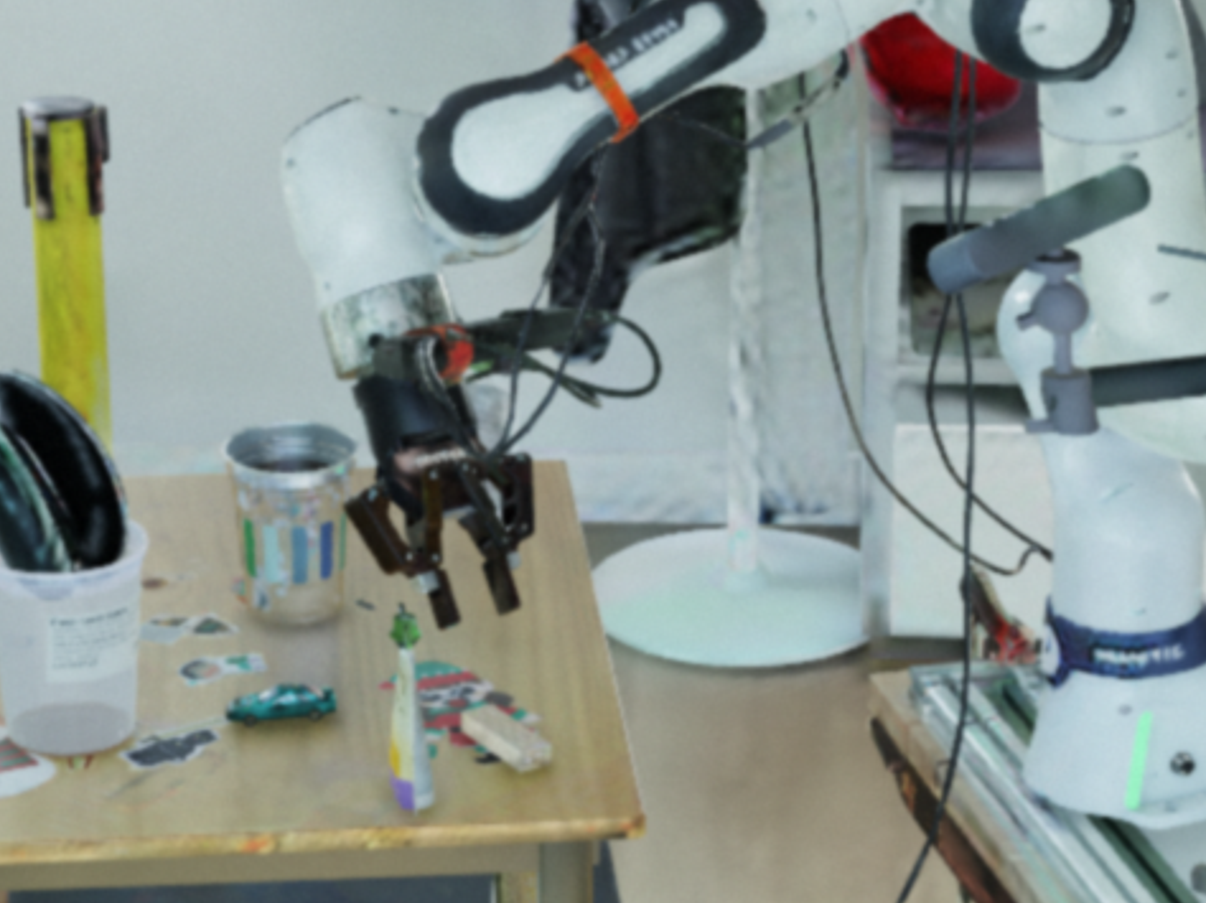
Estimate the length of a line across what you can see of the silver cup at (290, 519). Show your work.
Physical size ≈ 14.9 cm
Edge pixels: (290, 419), (290, 625)
Size in pixels = 625 - 419 = 206 px
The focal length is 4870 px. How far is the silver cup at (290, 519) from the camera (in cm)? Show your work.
Depth = focal length × physical size / size in pixels = 4870 × 14.9 / 206 = 352.2 cm
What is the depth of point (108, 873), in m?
3.222
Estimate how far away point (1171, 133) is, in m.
3.393
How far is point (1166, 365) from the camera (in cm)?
288.7
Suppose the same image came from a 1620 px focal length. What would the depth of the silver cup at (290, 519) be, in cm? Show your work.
Depth = focal length × physical size / size in pixels = 1620 × 14.9 / 206 = 117.2 cm
